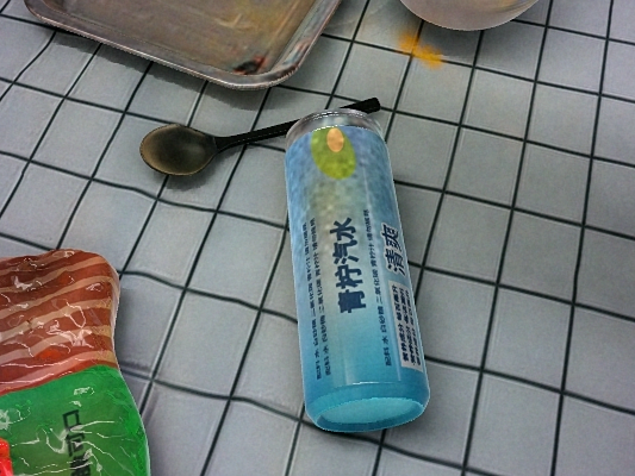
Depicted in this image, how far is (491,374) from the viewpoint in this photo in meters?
0.346

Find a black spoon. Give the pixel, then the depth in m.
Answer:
[163, 149], 0.404 m

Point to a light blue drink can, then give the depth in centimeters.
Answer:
[336, 145], 34.7 centimeters

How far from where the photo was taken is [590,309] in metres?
0.362

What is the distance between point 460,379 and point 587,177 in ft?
0.461

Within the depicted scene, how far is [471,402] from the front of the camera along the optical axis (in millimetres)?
340

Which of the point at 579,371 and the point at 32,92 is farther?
the point at 32,92

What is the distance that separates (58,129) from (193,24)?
0.106 meters

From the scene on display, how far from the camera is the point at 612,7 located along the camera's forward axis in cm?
46.9

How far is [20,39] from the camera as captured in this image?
0.453 metres

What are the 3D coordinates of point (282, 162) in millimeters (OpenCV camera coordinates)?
(-19, -42, 407)

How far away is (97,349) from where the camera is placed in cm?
30.9

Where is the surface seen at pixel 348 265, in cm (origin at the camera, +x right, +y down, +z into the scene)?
(1.3, 1.2, 31.5)

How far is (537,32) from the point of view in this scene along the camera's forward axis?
45.9cm

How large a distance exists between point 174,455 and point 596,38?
34.8 cm

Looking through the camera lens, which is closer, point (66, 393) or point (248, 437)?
point (66, 393)

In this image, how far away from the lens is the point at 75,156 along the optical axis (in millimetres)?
409

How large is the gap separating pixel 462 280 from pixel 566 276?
53mm

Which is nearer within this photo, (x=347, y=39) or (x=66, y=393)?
(x=66, y=393)
